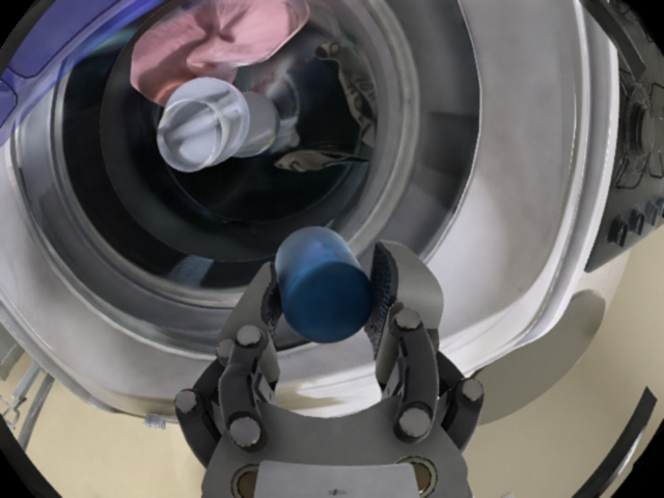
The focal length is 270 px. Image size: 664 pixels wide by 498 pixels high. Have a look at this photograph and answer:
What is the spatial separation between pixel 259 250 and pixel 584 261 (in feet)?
1.338

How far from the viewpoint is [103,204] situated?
0.237 metres

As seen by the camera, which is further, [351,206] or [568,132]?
[351,206]

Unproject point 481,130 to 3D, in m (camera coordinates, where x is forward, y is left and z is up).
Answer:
(0.152, -0.104, 0.082)

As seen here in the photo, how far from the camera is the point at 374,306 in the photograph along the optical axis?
11.6 centimetres

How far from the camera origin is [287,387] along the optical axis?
20.3 cm

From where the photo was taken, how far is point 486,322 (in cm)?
17.2

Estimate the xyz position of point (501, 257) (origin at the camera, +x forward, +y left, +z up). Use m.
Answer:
(0.165, -0.121, -0.006)

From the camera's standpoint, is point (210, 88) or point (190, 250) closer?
point (210, 88)

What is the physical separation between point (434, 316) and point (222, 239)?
0.411m

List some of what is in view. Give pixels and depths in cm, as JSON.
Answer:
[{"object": "beige printed cloth", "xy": [359, 105], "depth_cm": 30.8}, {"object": "blue cap", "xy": [323, 288], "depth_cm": 10.5}]

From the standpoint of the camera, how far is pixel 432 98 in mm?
177

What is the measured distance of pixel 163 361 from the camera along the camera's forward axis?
0.218m

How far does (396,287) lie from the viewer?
8.7 centimetres

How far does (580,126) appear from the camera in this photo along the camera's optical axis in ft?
0.299

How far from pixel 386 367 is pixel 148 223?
396 millimetres

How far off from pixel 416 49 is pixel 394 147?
0.089 meters

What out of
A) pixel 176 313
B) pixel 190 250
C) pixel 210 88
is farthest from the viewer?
pixel 190 250
